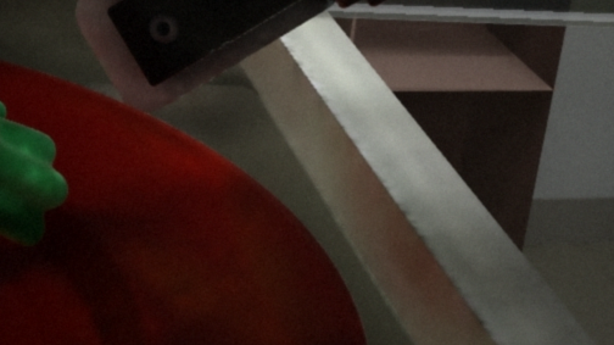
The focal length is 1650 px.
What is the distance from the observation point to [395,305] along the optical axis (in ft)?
0.980

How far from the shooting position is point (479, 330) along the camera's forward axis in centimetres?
26.3

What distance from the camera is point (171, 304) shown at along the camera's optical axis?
30.3cm

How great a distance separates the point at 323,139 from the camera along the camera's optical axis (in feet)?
1.111

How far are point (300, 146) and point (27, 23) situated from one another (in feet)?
0.322

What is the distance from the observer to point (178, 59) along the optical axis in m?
0.248

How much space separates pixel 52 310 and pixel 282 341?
4.8 centimetres

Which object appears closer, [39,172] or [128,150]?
[39,172]

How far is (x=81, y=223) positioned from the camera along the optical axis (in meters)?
0.329

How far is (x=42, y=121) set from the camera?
36.3 centimetres

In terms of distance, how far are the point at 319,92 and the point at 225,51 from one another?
91mm

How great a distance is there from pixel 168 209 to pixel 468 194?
6.4cm

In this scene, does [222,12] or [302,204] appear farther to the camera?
[302,204]

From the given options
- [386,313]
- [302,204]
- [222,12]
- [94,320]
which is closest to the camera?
[222,12]

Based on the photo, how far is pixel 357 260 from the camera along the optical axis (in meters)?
0.358

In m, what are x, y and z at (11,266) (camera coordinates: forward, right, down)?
(0.325, -0.058, 0.018)

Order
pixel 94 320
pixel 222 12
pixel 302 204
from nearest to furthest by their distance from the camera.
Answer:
pixel 222 12
pixel 94 320
pixel 302 204

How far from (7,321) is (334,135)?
74mm

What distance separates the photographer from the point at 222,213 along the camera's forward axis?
0.332 meters

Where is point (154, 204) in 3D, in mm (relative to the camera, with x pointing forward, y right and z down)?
(335, -31, 6)

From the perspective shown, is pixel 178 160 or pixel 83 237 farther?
pixel 178 160

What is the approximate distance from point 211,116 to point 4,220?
119mm

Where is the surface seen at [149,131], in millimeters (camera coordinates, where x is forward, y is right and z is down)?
(361, -34, -9)
